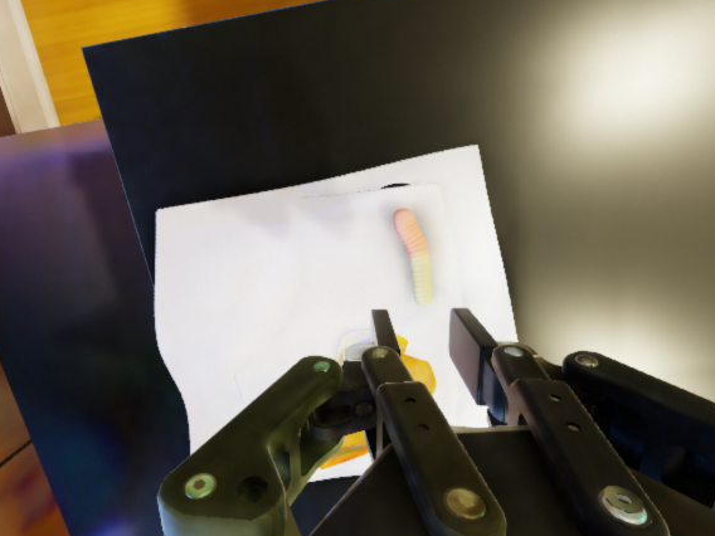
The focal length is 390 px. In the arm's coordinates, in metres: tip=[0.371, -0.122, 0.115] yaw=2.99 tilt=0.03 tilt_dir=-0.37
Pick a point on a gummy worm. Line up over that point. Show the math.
Gummy worm: pixel (417, 257)
Spot straight below the gripper: (402, 287)
Error right in the image ≈ 0.007 m
Error up in the image ≈ 0.019 m
Image right, in the arm's axes = (cos(yaw), sin(yaw)) = (cos(2.99), sin(2.99)) = (-0.989, 0.151)
Image up, in the arm's axes = (-sin(yaw), cos(yaw)) = (-0.151, -0.989)
Move = error right × image right + error up × image up = 0.007 × (-0.989, 0.151) + 0.019 × (-0.151, -0.989) = (-0.010, -0.018) m
Target = tip + move = (0.371, -0.122) + (-0.010, -0.018) = (0.361, -0.140) m
Length of the move = √((-0.010)² + (-0.018)²) = 0.021 m
Lined up already (within 0.02 m)? 0.021 ≥ 0.02, so no
